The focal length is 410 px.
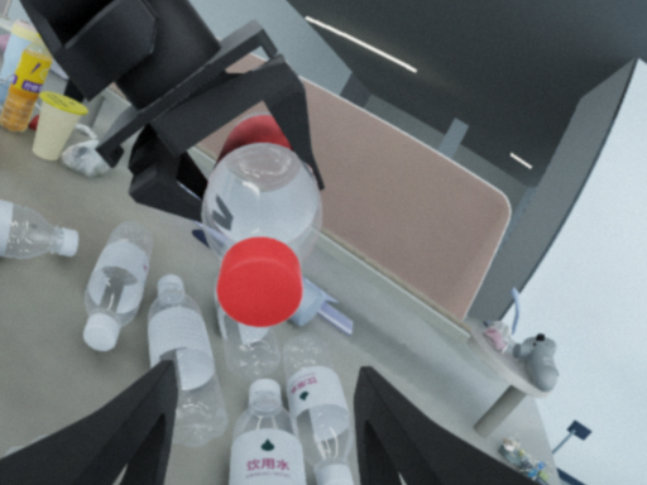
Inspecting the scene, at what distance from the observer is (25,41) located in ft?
2.24

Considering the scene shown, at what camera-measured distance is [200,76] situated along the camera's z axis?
16.3cm

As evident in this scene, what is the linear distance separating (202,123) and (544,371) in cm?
53.4

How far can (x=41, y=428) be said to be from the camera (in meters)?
0.22

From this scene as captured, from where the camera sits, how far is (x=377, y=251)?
61.2 centimetres

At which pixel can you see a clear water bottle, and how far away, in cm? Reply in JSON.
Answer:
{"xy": [17, 239], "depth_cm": 32.1}

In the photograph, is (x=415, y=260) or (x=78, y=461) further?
(x=415, y=260)

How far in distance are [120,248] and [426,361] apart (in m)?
0.58

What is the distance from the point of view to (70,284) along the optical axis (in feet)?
1.24

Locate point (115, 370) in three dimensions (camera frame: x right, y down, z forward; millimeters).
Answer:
(-183, 122, 323)

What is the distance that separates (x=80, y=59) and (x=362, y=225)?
501 mm

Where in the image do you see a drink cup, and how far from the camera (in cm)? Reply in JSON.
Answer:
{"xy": [49, 120], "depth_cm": 53.9}

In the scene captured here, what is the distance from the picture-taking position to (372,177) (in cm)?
60.2

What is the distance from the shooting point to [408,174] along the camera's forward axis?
585 mm

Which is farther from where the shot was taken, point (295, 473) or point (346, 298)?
point (346, 298)

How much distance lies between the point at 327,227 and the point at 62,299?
399mm

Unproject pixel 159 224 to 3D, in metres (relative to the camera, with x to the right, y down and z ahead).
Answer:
(-0.271, -0.028, 0.635)

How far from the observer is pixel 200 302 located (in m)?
0.51
